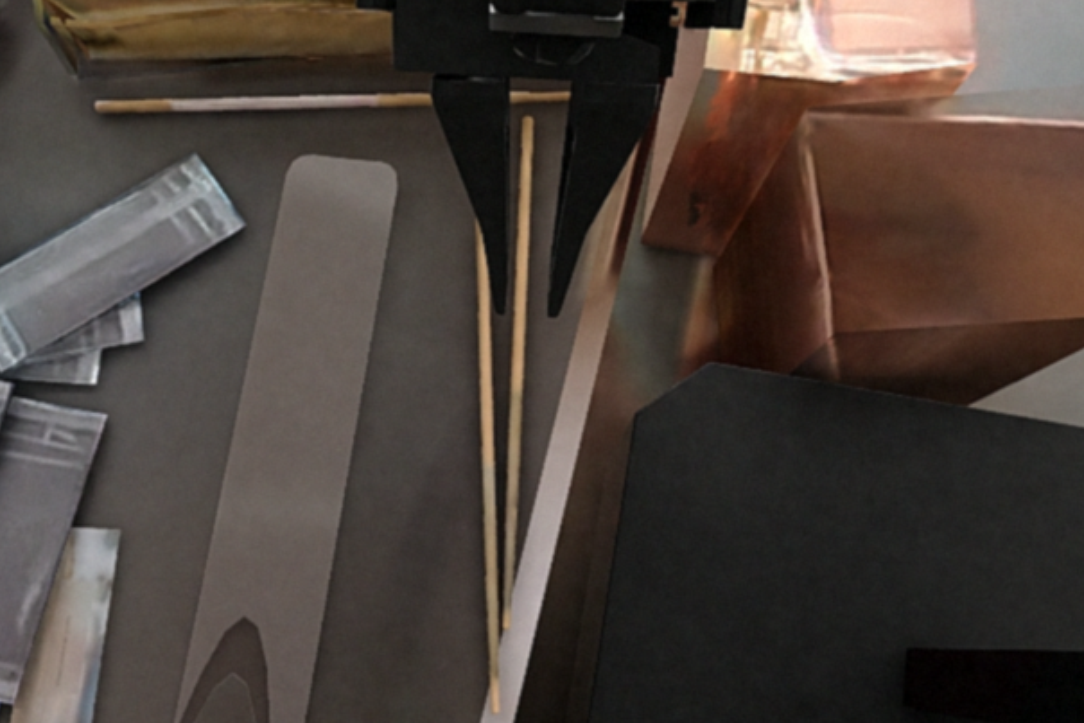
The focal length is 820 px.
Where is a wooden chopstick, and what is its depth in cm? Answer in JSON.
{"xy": [524, 158], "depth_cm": 38.7}
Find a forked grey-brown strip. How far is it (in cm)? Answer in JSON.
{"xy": [271, 429], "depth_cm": 36.2}
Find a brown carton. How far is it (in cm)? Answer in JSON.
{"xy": [982, 191], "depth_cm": 73.3}
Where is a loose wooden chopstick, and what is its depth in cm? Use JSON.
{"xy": [340, 101], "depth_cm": 39.5}
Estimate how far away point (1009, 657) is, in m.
0.570
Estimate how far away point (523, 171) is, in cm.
38.6
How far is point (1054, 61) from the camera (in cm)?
113.8
